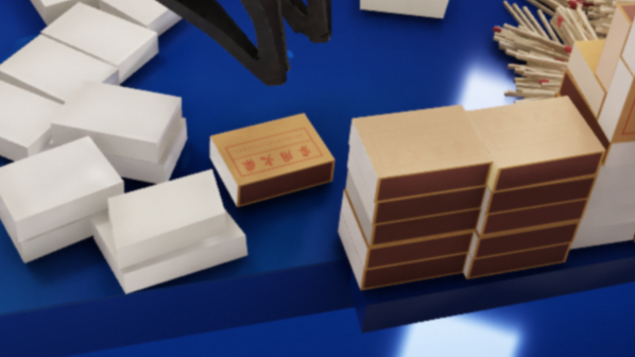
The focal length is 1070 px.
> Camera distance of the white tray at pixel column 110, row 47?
55.9 centimetres.
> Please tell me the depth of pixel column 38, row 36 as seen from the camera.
56.1 centimetres.
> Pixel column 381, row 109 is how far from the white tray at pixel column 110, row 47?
14.5 centimetres.
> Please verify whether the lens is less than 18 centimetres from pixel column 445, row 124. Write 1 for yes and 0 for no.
0
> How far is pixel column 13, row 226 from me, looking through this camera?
46.0 centimetres.
